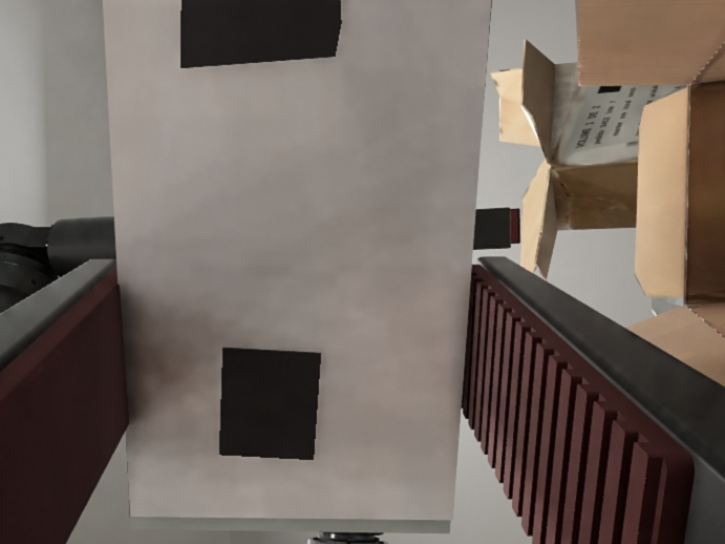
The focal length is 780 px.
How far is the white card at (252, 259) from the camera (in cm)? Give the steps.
Real size ≈ 4.9 cm
Endpoints: (116, 259), (471, 259)
Size in pixels = 471 - 116 = 355 px
Depth = focal length · real size / size in pixels = 780 · 4.9 / 355 = 10.8 cm
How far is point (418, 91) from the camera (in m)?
0.102
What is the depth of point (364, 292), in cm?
10.9
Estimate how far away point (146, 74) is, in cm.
10.1
